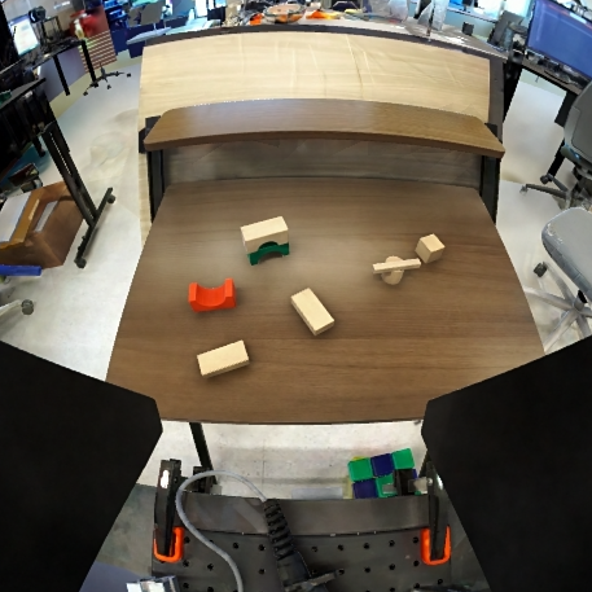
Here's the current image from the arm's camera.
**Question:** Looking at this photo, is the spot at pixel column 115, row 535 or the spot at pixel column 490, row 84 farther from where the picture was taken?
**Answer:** Ranking the spot at pixel column 115, row 535 and the spot at pixel column 490, row 84 by depth, the farther comes out as the spot at pixel column 490, row 84.

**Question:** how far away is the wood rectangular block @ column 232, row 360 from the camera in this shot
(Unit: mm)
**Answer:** In camera coordinates, the wood rectangular block @ column 232, row 360 has a depth of 393mm.

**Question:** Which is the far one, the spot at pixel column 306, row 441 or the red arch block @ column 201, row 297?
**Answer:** As for the spot at pixel column 306, row 441 and the red arch block @ column 201, row 297, the farther away is the spot at pixel column 306, row 441.

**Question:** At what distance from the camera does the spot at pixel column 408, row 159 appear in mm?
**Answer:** From where the picture was taken, the spot at pixel column 408, row 159 is about 603mm away.

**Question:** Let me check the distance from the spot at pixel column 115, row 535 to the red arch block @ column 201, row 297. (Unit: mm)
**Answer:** The straight-line distance between the spot at pixel column 115, row 535 and the red arch block @ column 201, row 297 is 320mm.

